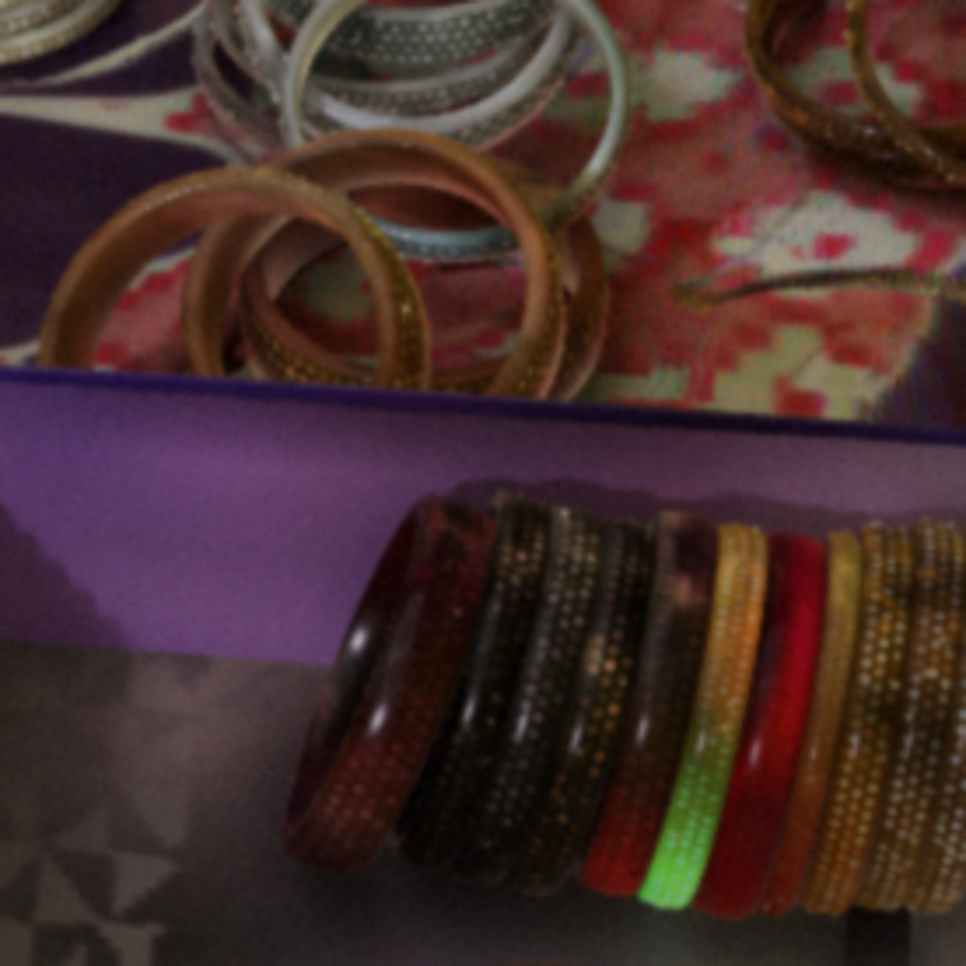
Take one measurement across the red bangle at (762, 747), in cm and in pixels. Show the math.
Real size ≈ 6.5 cm
Edges: (727, 919), (807, 536)
Size in pixels = √((807 - 727)² + (919 - 536)²) = 391 px
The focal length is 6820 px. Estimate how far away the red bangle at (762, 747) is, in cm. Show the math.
Depth = focal length × real size / size in pixels = 6820 × 6.5 / 391 = 113.4 cm
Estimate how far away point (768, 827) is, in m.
1.113
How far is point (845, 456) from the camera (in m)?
1.153
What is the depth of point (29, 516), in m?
1.198
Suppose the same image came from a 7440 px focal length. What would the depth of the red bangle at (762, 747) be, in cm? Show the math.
Depth = focal length × real size / size in pixels = 7440 × 6.5 / 391 = 123.7 cm
